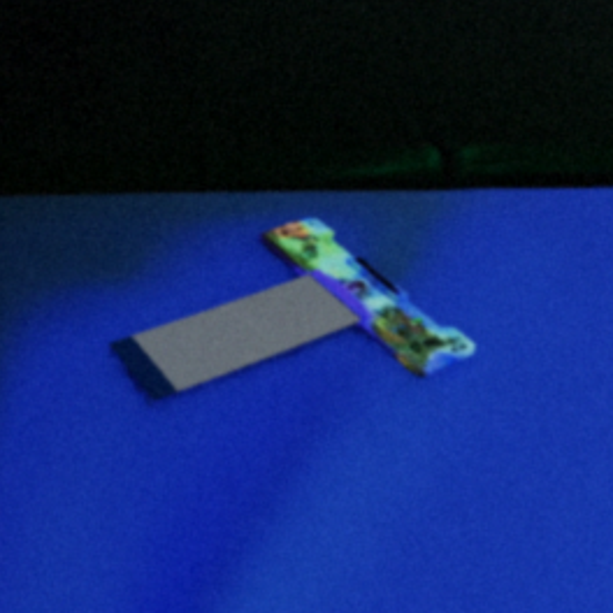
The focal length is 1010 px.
1. Camera-to-circuit board at pixel (226, 333) range?
0.41 m
2. Could you estimate how far the spot at (602, 565) is from the camera?
0.33 m
3. What's the distance from my viewpoint to the spot at (33, 321)?
0.41 m
4. depth from camera for the spot at (467, 340)
0.41 m
